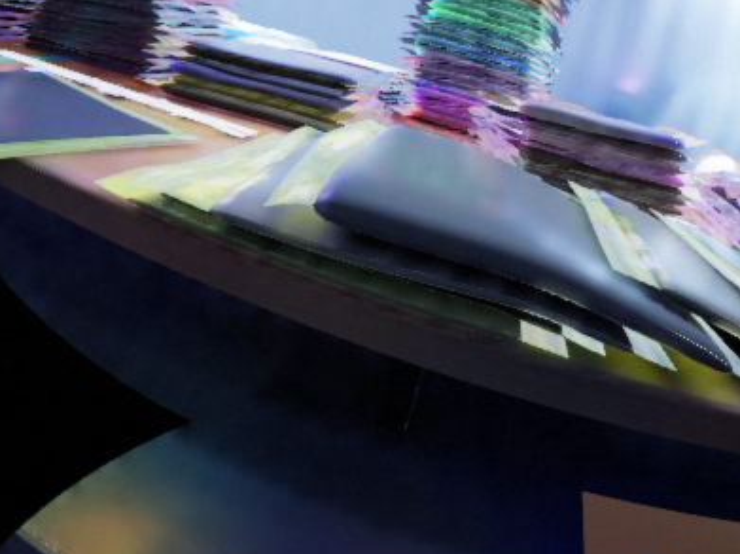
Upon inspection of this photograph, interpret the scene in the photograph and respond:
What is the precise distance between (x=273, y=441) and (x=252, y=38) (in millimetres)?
891

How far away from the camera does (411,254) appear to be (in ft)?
1.12

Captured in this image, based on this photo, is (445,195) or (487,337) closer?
(487,337)

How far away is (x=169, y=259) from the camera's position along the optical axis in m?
0.38

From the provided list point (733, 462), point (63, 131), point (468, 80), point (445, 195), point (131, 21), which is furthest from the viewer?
point (468, 80)

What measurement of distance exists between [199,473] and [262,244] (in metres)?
0.30

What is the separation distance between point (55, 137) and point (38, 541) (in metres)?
0.33

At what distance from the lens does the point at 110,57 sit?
833 millimetres

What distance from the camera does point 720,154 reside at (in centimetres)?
147.9

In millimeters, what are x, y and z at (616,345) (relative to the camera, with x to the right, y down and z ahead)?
(136, 41, 319)

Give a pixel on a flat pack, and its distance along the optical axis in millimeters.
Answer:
[347,165], 375 millimeters

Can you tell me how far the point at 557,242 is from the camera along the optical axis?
1.122ft

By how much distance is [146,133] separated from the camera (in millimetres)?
533

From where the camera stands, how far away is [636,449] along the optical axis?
0.73 m

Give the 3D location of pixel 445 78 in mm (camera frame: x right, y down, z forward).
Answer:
(144, -388, 1126)

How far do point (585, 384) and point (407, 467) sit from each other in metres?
0.35

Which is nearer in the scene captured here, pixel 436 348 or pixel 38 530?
pixel 436 348

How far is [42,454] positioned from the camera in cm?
1.6
